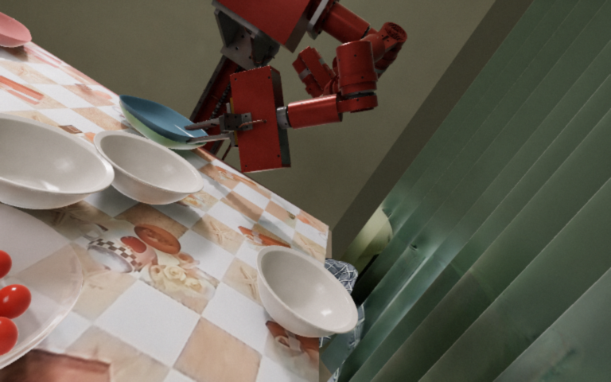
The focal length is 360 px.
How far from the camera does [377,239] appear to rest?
1.447 meters

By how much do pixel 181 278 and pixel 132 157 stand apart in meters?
0.210

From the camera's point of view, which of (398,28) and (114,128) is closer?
(114,128)

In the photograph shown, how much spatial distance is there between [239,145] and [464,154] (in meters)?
0.867

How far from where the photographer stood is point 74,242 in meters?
0.331

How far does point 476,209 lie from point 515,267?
0.872 ft

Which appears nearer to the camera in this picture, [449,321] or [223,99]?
[449,321]

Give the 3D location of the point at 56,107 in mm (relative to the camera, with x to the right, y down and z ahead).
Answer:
(-371, -125, 540)

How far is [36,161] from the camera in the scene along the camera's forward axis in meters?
0.379

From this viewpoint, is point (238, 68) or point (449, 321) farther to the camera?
point (238, 68)

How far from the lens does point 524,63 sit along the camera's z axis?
1239 millimetres

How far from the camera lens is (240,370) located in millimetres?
313

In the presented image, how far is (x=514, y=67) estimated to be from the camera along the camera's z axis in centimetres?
125.7

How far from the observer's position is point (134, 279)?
13.12 inches

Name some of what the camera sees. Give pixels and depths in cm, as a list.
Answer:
- green square bowl [148,133]: 60.4 cm
- white bowl [33,162]: 37.6 cm

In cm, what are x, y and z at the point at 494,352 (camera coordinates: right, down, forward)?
(32.2, 27.6, 61.7)

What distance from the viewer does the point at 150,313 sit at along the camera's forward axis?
0.311 m

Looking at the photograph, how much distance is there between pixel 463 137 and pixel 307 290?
107.9 centimetres
